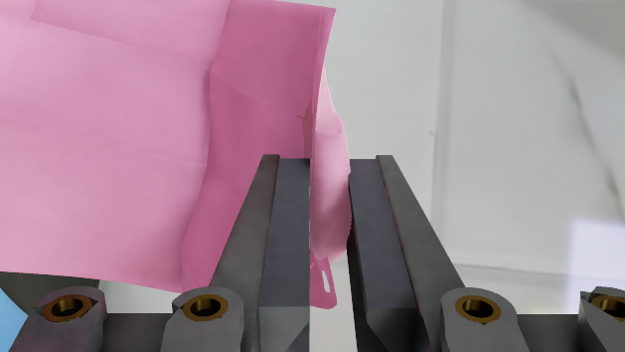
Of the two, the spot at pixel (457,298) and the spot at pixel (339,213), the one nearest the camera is the spot at pixel (457,298).
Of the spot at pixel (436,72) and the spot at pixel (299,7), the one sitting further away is the spot at pixel (436,72).
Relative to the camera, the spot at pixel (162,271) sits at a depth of 22.9 centimetres.
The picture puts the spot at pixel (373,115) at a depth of 56.4 centimetres.
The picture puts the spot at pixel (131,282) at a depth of 23.3 centimetres.
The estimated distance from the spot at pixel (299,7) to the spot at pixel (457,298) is 9.5 centimetres.
